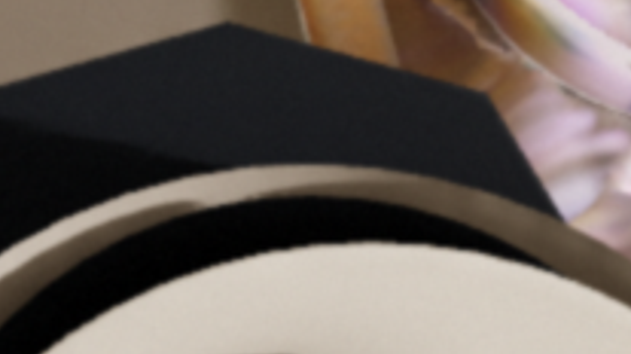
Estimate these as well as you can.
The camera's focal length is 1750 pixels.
From the spot at (486, 239), how far is the spot at (38, 288) (cm)? Tell me briefly.
=> ~3.2 cm
What's the distance between the spot at (367, 102) and the spot at (589, 25) (cm)? Tell me briefly.
=> roughly 9.9 cm
Which of these is closer to the viewer: the spot at (367, 102) or the spot at (501, 273)? Tell me briefly.
=> The spot at (501, 273), it seems.
How far is the spot at (419, 166) from the spot at (464, 148) (cm)? Tell me briefly.
=> approx 0.4 cm
How far away from the viewer does the spot at (589, 25) sit (cm)? Answer in a sentence.
=> The camera is 22.0 cm from the spot at (589, 25).
depth of the spot at (464, 148)
In cm, please. Tell me briefly.
=> Roughly 12.7 cm.
What depth would a depth sensor at the camera report for the spot at (419, 166) (cm)? Answer in a sentence.
=> The spot at (419, 166) sits about 12.6 cm away.
What distance is the spot at (38, 288) from the camera at (cm)? Tell me briefly.
=> Roughly 12.3 cm from the viewpoint.
